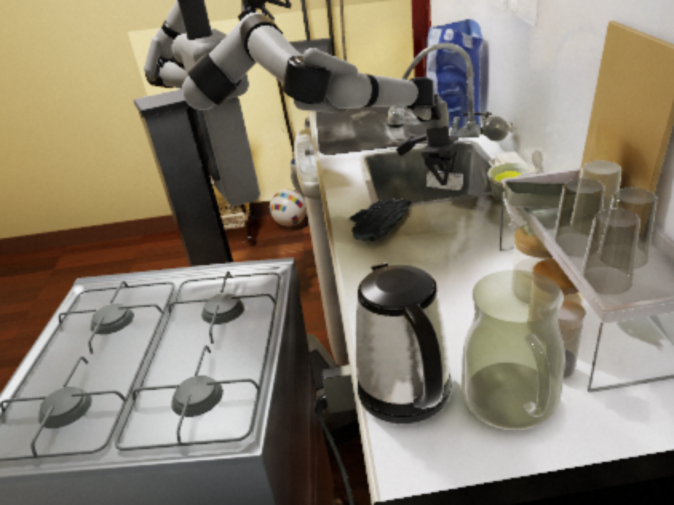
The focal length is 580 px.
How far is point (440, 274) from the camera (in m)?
1.20
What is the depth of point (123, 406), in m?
1.01
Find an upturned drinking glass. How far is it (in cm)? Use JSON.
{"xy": [607, 248], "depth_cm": 82.9}
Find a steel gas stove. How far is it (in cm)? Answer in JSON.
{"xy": [157, 376], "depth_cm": 108.0}
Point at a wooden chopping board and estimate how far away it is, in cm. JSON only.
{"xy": [649, 87], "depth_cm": 90.1}
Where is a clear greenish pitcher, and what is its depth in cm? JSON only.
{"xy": [499, 342], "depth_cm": 76.4}
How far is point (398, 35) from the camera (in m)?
3.02
